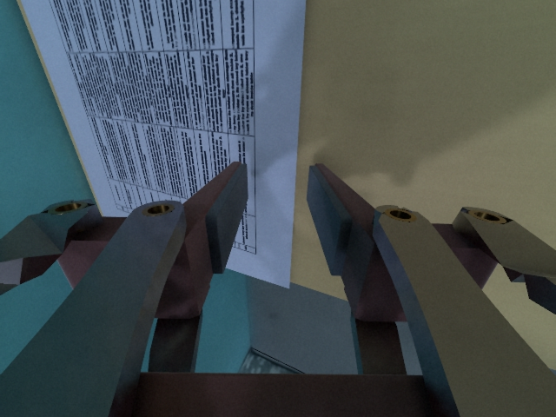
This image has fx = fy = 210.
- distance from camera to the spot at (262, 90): 111 mm
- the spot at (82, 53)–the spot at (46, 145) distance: 97 mm
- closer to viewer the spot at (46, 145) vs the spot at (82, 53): The spot at (82, 53)
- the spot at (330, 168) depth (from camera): 116 mm
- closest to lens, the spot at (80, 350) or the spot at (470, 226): The spot at (80, 350)
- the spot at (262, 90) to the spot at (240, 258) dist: 121 mm
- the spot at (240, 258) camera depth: 169 mm
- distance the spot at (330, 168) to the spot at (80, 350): 114 mm
